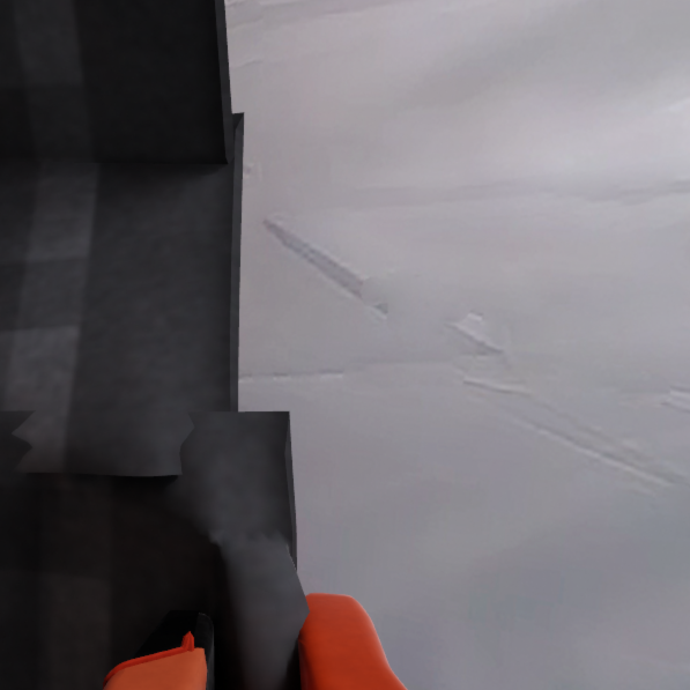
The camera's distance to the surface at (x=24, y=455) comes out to 13.8 cm.
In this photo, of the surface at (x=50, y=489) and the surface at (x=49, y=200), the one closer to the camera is the surface at (x=50, y=489).
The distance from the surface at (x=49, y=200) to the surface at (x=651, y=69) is 52.0 cm.
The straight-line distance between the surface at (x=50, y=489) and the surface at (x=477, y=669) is 52.4 cm.
